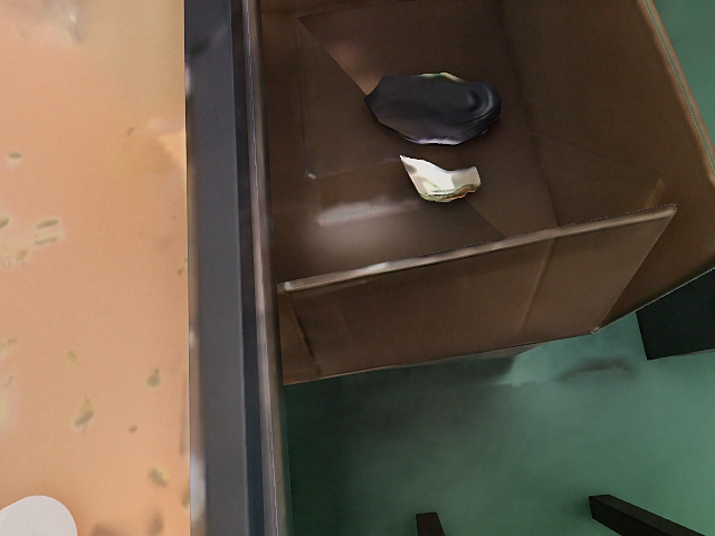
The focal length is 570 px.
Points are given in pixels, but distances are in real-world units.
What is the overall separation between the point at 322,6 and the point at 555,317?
37.7cm

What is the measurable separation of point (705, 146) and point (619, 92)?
8.2 cm

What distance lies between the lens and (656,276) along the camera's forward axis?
14.82 inches

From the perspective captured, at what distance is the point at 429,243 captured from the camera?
49.9 centimetres

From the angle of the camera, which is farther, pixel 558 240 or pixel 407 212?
pixel 407 212

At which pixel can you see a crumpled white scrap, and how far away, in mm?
[454,188], 475 mm

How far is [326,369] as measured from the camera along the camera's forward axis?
0.45 metres

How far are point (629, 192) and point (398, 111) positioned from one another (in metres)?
0.21

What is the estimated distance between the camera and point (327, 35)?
0.56m

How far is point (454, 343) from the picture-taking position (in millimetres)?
442

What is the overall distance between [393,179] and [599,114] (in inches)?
7.05

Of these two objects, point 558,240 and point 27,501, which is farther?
point 558,240

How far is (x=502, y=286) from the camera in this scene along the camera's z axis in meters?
0.36

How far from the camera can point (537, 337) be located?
1.504ft

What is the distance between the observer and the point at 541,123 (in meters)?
0.49

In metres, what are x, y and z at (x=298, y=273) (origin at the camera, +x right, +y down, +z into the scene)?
(-0.051, 0.004, 0.499)

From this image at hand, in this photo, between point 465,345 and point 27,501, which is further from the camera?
point 465,345

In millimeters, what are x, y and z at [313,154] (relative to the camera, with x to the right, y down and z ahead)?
(-41, -104, 528)
